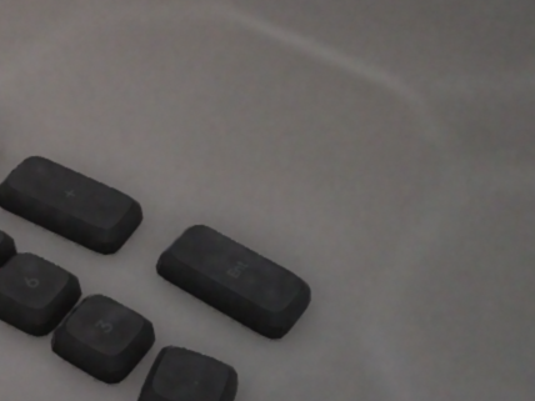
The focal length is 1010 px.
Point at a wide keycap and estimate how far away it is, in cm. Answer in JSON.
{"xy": [281, 304], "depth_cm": 23.0}
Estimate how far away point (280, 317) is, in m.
0.229
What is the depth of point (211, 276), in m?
0.234
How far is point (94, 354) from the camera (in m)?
0.216
